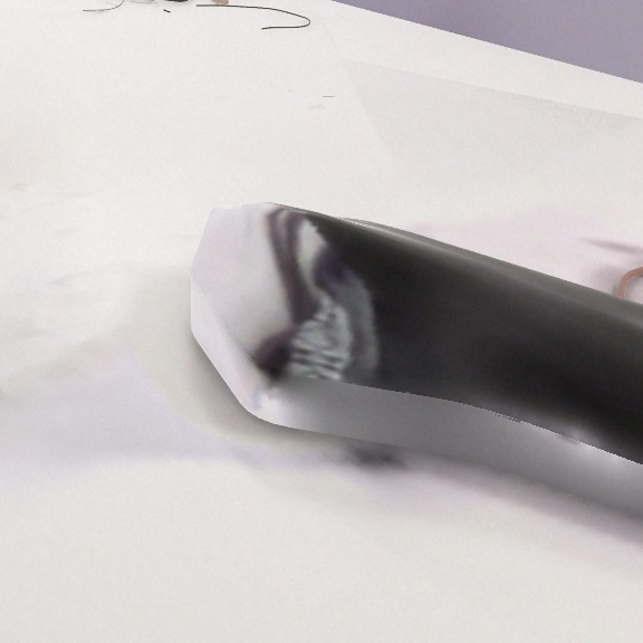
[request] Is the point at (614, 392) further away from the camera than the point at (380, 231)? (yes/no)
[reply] no
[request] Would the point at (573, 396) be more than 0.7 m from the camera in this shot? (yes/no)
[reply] no
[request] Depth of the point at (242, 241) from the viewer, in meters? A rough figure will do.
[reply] 0.45
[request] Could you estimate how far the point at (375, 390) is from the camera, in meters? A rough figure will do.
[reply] 0.37
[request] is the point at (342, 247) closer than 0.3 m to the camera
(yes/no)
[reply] no
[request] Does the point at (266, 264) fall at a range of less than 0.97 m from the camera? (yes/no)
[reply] yes
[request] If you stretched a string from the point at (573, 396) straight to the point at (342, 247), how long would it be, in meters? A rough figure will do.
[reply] 0.15
